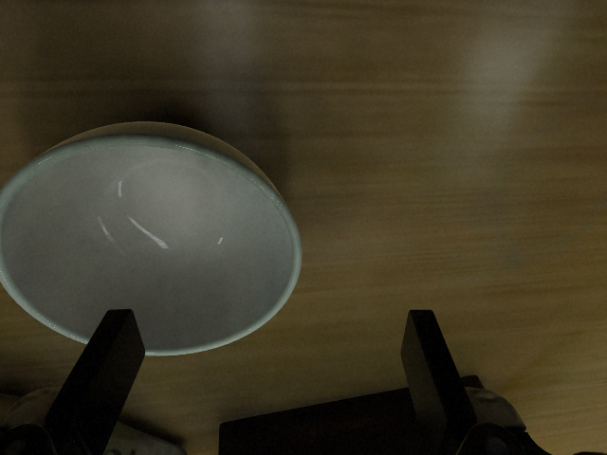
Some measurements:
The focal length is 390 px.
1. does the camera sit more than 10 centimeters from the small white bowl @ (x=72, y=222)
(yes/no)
yes
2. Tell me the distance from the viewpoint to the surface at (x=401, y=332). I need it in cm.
approx. 34.4 centimeters
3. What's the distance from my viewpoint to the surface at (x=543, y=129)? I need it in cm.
approx. 23.4 centimeters
